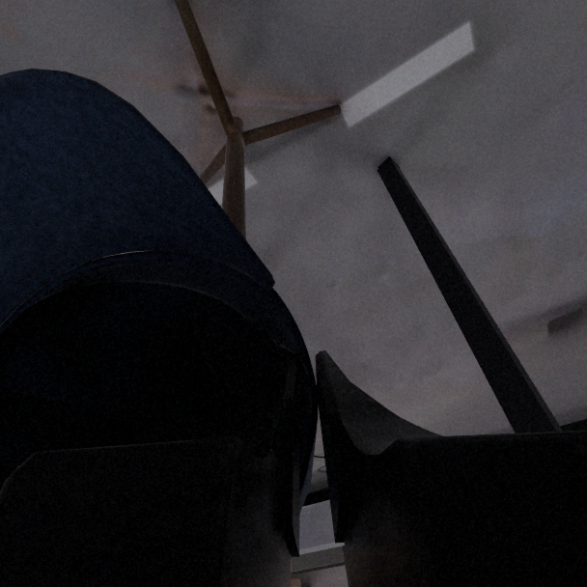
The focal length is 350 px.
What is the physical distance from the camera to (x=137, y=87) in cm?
74.6

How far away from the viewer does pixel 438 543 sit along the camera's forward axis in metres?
0.026

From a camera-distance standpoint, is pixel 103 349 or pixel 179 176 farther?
pixel 103 349

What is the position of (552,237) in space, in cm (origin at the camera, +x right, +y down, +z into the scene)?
(84.6, -18.4, 114.1)

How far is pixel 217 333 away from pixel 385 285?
1109mm

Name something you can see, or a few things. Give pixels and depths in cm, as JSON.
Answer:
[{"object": "brown wooden coat rack", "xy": [226, 157], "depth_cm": 58.1}]

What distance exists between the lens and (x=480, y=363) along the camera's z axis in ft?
1.636

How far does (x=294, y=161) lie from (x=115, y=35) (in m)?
0.430

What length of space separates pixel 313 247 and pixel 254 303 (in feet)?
3.137

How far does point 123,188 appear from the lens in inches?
5.02

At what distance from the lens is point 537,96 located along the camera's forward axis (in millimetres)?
822

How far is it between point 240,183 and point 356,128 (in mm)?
459

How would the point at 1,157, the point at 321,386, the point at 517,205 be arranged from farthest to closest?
the point at 517,205
the point at 1,157
the point at 321,386

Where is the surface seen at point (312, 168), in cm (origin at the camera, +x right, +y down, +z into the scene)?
(4.9, -31.9, 90.4)

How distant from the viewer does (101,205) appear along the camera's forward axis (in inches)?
5.14

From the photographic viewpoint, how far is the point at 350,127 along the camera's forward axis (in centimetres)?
84.0

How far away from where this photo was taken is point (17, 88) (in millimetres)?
126

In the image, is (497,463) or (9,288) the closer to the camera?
(497,463)
